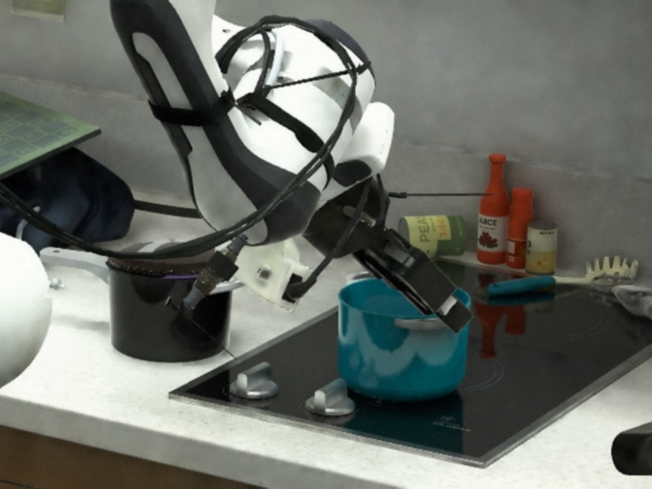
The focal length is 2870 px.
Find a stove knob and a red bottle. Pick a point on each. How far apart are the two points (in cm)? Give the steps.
Stove knob: at (334, 401), depth ~ 240.8 cm
Red bottle: at (490, 237), depth ~ 283.5 cm
Offset in the image plane ~ 21.8 cm
Depth offset = 283.5 - 240.8 = 42.7 cm
Total distance = sqrt(offset in the image plane**2 + depth offset**2) = sqrt(21.8**2 + 42.7**2) = 47.9 cm
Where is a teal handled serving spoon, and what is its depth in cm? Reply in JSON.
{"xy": [538, 283], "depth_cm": 274.2}
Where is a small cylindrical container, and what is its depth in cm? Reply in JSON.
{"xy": [538, 265], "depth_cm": 280.6}
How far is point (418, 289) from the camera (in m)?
2.30
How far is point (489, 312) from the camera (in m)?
2.68
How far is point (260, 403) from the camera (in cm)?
242.5
